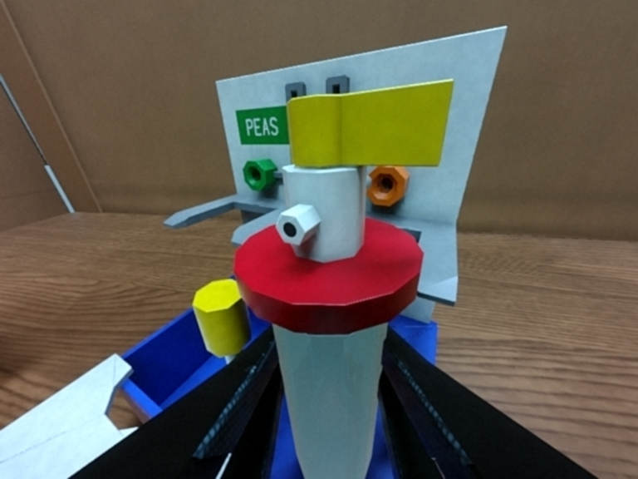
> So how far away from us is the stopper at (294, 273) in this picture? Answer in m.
That's 0.052 metres.
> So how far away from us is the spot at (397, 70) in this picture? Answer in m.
That's 0.102 metres.
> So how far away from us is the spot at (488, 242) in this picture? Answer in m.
That's 0.384 metres.
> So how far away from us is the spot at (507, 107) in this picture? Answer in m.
That's 0.332 metres.
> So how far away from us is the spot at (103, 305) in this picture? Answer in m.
That's 0.267 metres.
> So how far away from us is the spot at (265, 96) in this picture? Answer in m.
That's 0.138 metres.
